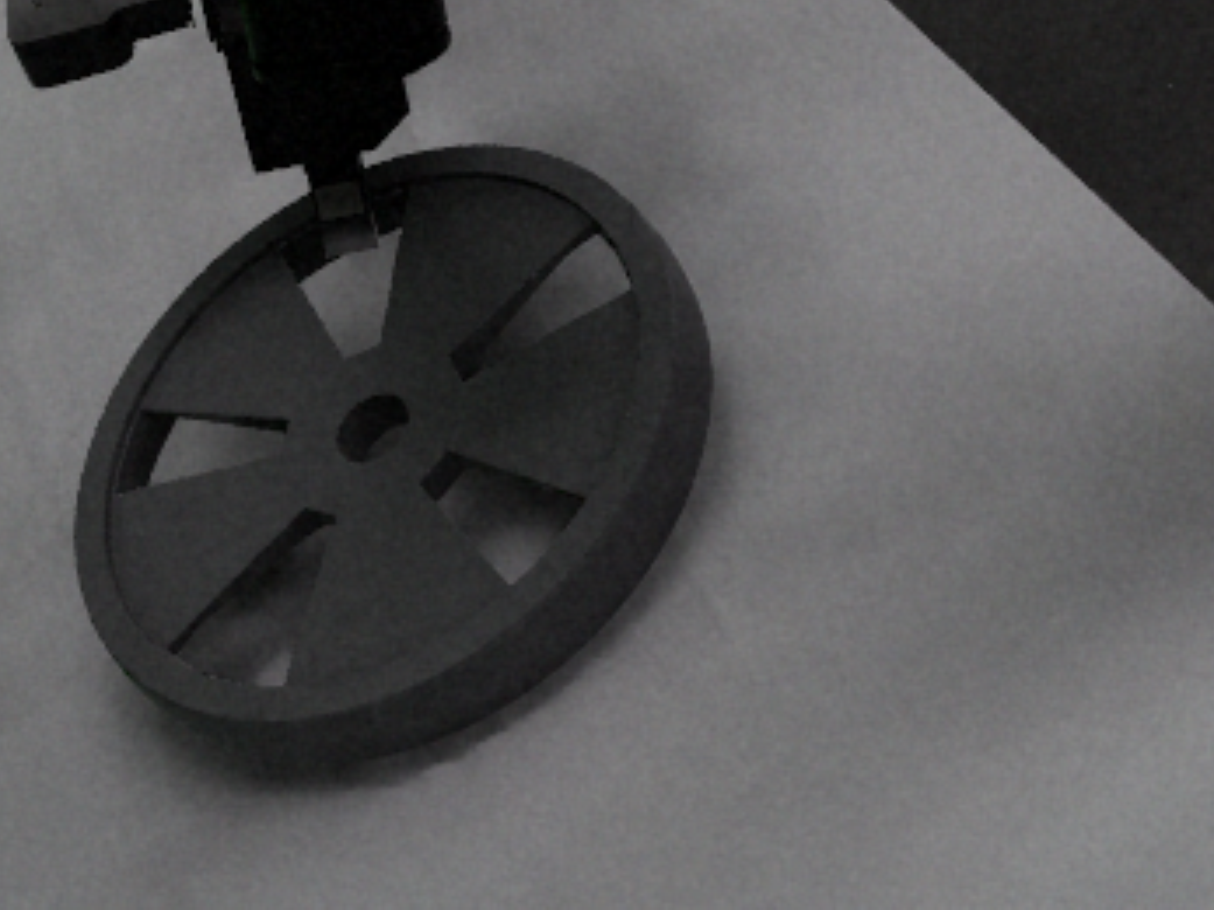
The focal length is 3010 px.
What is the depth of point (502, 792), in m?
1.144
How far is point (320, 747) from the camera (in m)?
1.186
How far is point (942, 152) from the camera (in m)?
1.285
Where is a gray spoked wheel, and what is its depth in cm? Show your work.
Position in the image: (442, 663)
Opposite edges: (150, 701), (639, 212)
Size in pixels = √((639 − 150)² + (701 − 212)²) = 692 px
Real size ≈ 28.5 cm
Depth = focal length × real size / size in pixels = 3010 × 28.5 / 692 = 124.0 cm
